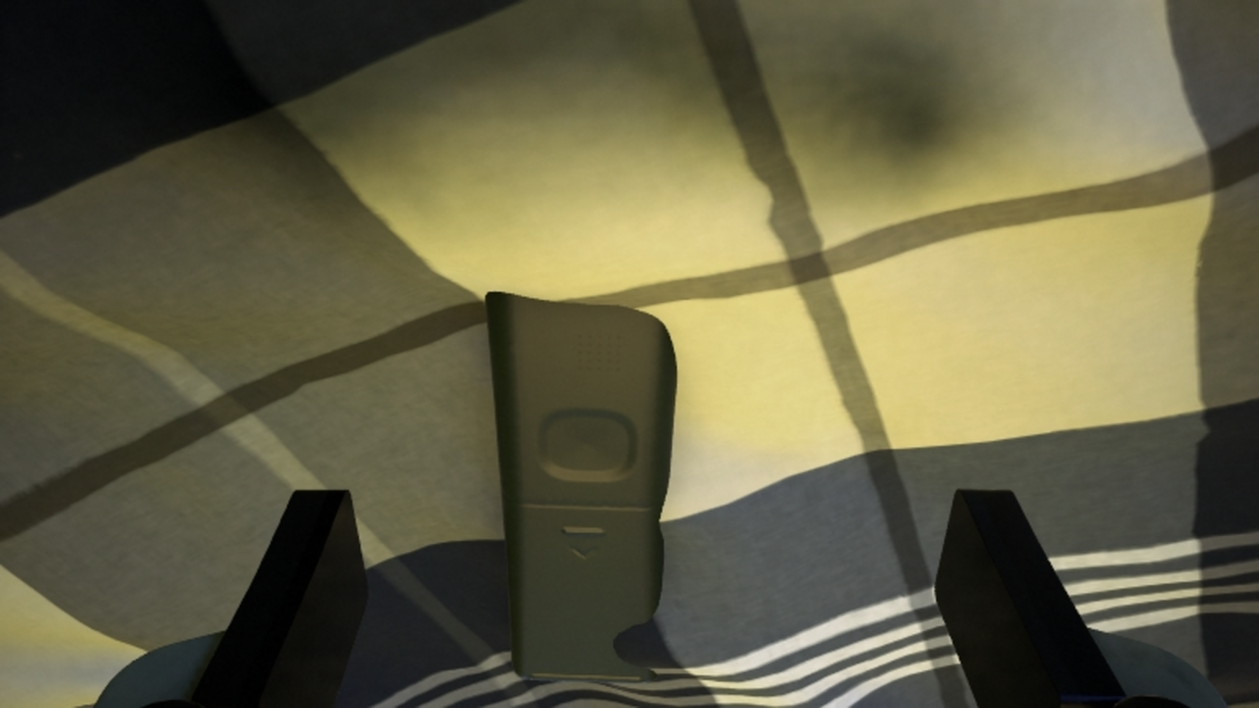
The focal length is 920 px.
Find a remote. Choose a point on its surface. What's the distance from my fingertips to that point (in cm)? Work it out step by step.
Where the fingertips would meet: pixel (650, 483), depth ~ 14.7 cm
Remote: pixel (607, 564), depth ~ 26.6 cm
Forward = object depth - fingertip depth = 26.6 - 14.7 = 11.9 cm
Right of the fingertips ~ -1.0 cm
Down from the fingertips ~ 4.0 cm
Total distance = sqrt(forward**2 + right**2 + down**2) = sqrt(11.9**2 + (-1.0)**2 + 4.0**2) = 12.6 cm
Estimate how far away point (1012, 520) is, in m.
0.12
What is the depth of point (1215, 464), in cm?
24.8
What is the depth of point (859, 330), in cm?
21.5
